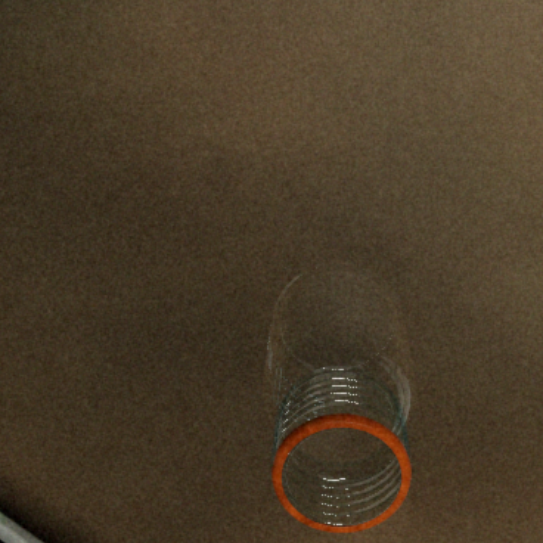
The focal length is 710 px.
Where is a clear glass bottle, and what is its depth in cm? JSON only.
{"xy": [354, 406], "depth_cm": 21.4}
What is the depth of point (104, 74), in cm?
27.6
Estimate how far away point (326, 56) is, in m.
0.27
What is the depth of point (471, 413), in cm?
32.3
